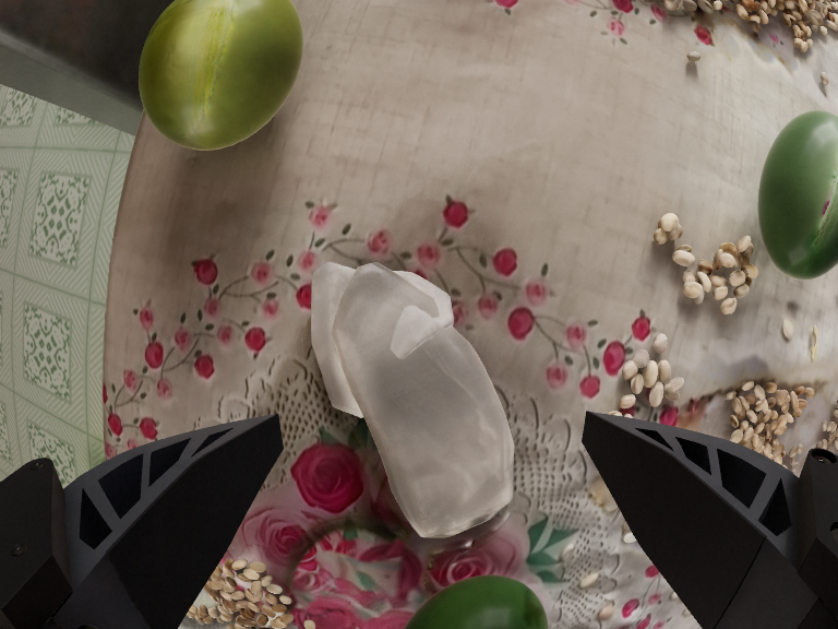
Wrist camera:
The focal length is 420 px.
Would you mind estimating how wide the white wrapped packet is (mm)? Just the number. 52
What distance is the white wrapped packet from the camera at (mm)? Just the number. 149
